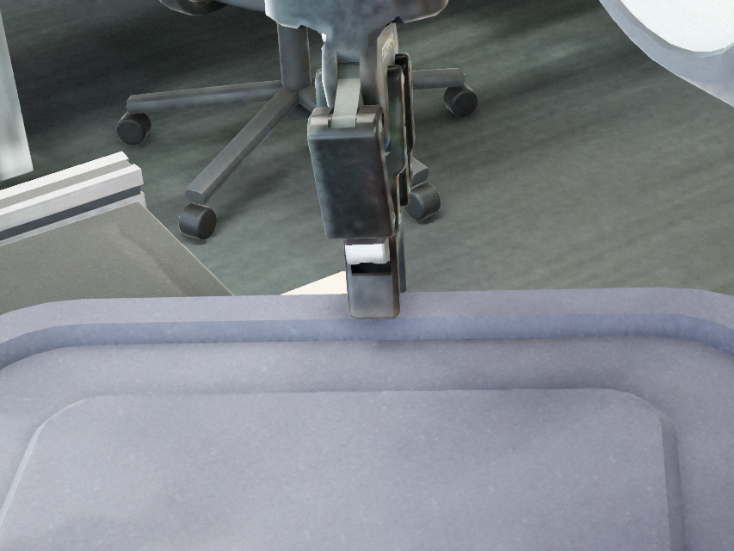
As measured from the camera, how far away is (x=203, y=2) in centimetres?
261.8

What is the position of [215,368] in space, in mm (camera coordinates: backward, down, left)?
(-693, 39, 64)

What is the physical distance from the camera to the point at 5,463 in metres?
0.65

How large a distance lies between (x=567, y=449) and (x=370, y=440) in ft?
0.25

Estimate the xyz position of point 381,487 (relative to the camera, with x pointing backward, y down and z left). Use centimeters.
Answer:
(-61.0, 7.9, -0.5)

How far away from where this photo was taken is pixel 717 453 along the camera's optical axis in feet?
2.02

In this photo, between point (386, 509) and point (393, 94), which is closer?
point (386, 509)

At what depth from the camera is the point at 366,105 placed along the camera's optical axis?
2.064 feet

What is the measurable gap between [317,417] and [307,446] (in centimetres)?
1.7

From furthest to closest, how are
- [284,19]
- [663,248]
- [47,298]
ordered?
[663,248] > [47,298] > [284,19]

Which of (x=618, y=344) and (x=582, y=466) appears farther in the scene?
(x=618, y=344)

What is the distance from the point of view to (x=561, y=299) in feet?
2.29

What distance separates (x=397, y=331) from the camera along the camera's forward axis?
2.287 feet

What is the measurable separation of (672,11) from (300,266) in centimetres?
248.5

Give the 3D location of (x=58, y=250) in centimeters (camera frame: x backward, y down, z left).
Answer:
(-129.1, -2.0, 24.2)

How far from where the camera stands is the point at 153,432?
651mm

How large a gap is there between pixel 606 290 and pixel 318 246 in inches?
79.19

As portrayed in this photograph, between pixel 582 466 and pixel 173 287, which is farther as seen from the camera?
pixel 173 287

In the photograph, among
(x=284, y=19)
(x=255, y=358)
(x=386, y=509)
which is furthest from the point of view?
(x=255, y=358)

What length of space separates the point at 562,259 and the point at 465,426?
6.618 ft

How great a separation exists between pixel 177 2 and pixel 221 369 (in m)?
1.94

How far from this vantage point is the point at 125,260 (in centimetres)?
127.4

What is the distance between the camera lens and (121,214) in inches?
52.43
